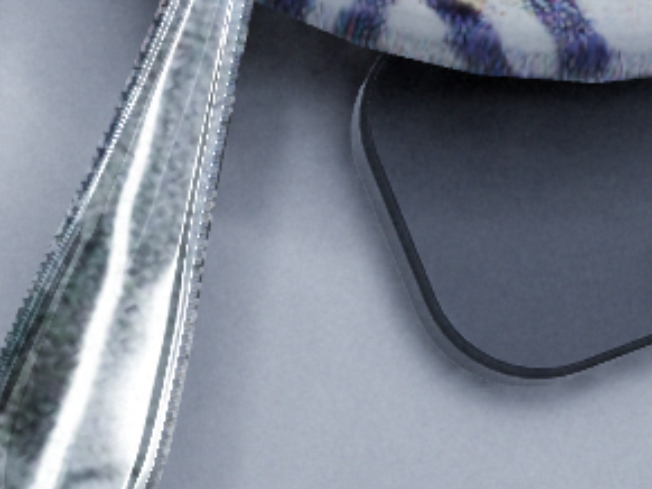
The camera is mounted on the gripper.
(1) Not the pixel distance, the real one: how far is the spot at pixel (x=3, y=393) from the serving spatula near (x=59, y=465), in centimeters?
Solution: 0.9 centimetres
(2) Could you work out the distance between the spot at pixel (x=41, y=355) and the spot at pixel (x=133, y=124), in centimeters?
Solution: 2.7 centimetres
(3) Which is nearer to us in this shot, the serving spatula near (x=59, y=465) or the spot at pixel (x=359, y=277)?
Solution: The serving spatula near (x=59, y=465)
